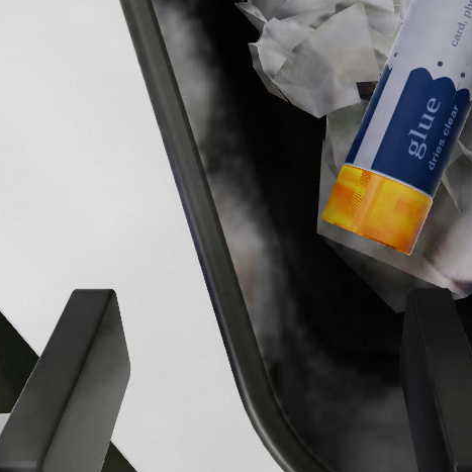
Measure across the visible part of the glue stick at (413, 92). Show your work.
Physical span ~ 2.6 cm
Endpoints: (379, 78), (468, 115)
Span in pixels = sqrt((468 - 379)**2 + (115 - 78)**2) = 96 px
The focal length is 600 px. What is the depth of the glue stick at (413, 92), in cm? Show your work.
Depth = focal length * physical span / span in pixels = 600 * 2.6 / 96 = 16.2 cm
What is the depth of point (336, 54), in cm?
19.4
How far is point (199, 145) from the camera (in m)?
0.111
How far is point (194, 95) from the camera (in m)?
0.127
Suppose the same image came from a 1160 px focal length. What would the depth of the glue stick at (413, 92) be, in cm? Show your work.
Depth = focal length * physical span / span in pixels = 1160 * 2.6 / 96 = 31.4 cm
